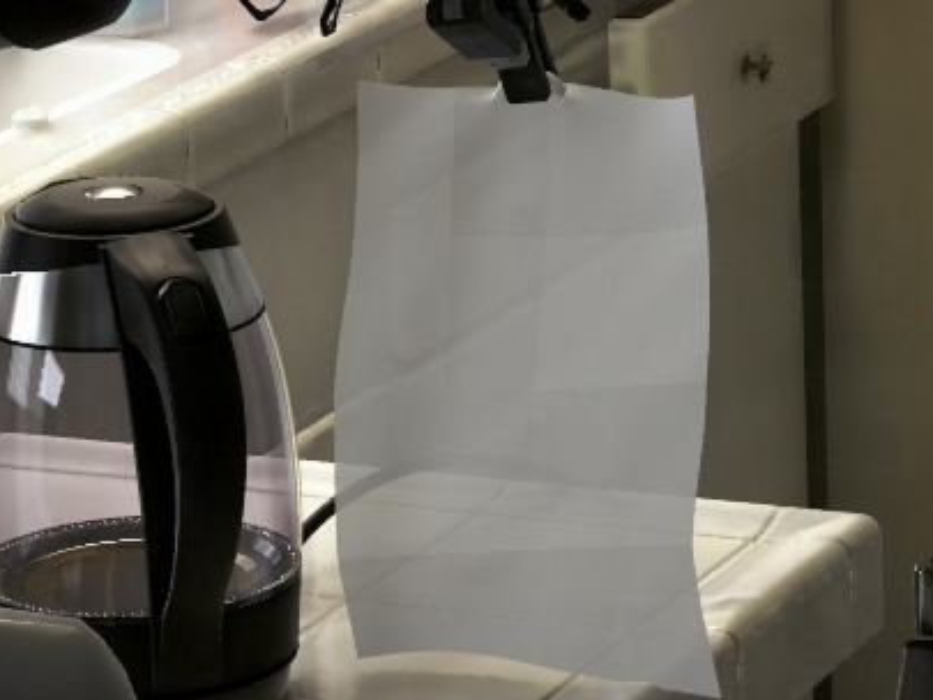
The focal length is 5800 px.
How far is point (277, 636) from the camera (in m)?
2.717
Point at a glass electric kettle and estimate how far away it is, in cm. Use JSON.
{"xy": [173, 487], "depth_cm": 265.0}
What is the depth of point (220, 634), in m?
2.681
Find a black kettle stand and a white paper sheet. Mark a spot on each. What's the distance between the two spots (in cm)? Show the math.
Black kettle stand: at (256, 696), depth: about 271.5 cm
White paper sheet: at (533, 404), depth: about 275.7 cm
Difference in the image plane: about 18.8 cm
Depth difference = 275.7 - 271.5 = 4.2 cm
Straight-line distance = sqrt(difference in the image plane^2 + depth difference^2) = sqrt(18.8^2 + 4.2^2) = 19.3 cm
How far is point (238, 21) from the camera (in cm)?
421.8
